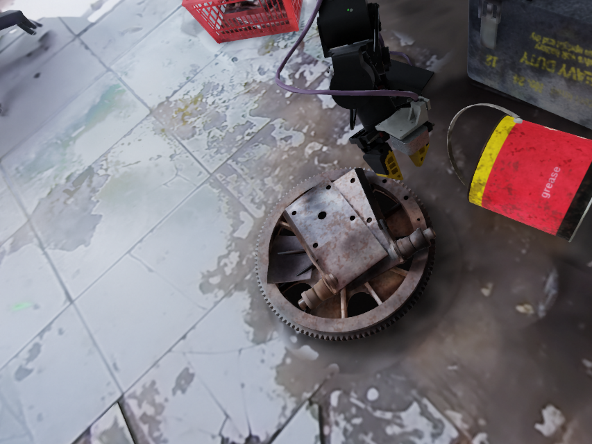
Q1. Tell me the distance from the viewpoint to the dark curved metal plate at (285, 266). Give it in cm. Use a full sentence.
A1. In camera coordinates, the dark curved metal plate at (285, 266) has a depth of 79.4cm.

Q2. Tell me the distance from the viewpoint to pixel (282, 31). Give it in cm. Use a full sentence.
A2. In camera coordinates, pixel (282, 31) has a depth of 111.5cm.

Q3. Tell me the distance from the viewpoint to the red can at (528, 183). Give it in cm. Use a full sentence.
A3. In camera coordinates, the red can at (528, 183) has a depth of 62.2cm.

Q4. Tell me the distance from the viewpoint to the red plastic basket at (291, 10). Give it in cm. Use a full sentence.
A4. In camera coordinates, the red plastic basket at (291, 10) has a depth of 104.1cm.

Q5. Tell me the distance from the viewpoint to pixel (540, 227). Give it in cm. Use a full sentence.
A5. In camera coordinates, pixel (540, 227) has a depth of 65.3cm.

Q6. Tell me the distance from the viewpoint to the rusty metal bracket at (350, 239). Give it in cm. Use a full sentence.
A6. In camera coordinates, the rusty metal bracket at (350, 239) has a depth of 73.2cm.

